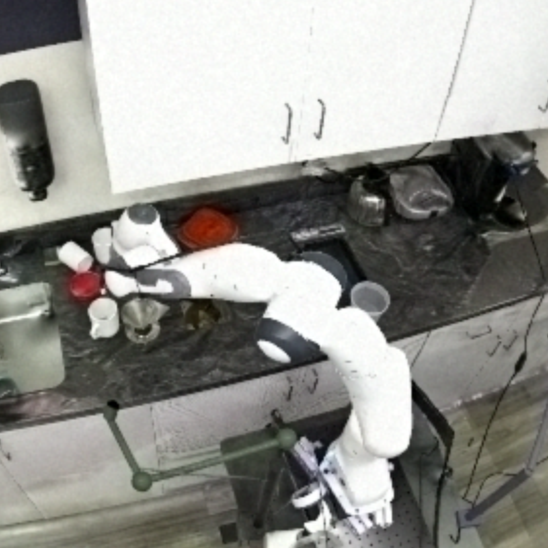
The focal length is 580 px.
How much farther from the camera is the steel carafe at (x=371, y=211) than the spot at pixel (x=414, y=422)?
about 0.26 m
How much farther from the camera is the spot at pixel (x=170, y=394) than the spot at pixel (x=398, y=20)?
about 0.29 m
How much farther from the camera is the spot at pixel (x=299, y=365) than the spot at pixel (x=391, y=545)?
about 0.24 m
